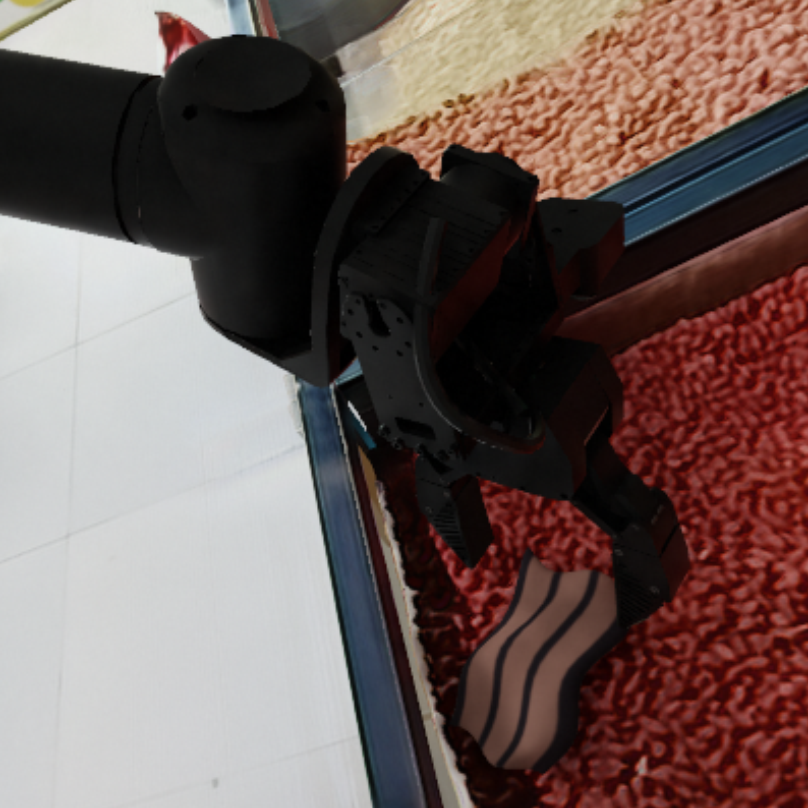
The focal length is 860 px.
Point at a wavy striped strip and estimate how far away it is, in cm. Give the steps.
Pixel: (552, 640)
Edge pixels: (490, 763), (584, 570)
Size in pixels = √((584 − 490)² + (763 − 570)²) = 215 px
True size ≈ 12.9 cm
Depth = focal length × true size ÷ size in pixels = 860 × 12.9 ÷ 215 = 51.6 cm
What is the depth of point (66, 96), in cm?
36.6
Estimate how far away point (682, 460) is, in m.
0.582
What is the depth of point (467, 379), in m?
0.402
